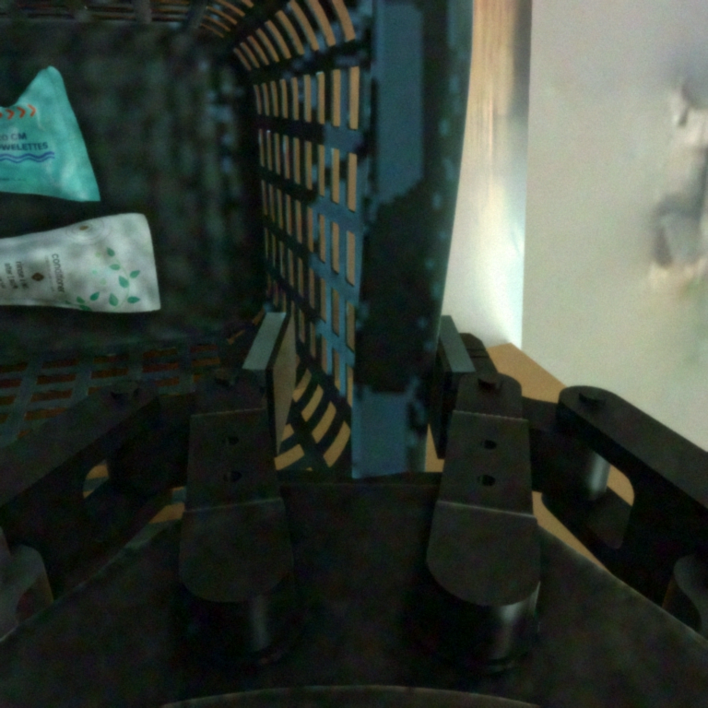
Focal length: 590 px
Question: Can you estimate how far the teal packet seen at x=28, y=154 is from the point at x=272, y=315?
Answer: 31.8 cm

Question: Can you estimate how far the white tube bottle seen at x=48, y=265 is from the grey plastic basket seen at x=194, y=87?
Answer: 16.2 cm

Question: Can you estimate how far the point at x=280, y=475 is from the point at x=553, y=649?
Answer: 4.6 cm

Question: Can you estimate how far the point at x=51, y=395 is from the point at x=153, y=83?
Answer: 27.3 cm

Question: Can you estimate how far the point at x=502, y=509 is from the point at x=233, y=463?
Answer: 3.7 cm

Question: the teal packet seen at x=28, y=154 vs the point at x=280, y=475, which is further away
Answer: The teal packet seen at x=28, y=154

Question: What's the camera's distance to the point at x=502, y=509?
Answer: 7.5 cm

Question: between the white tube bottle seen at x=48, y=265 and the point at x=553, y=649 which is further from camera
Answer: The white tube bottle seen at x=48, y=265

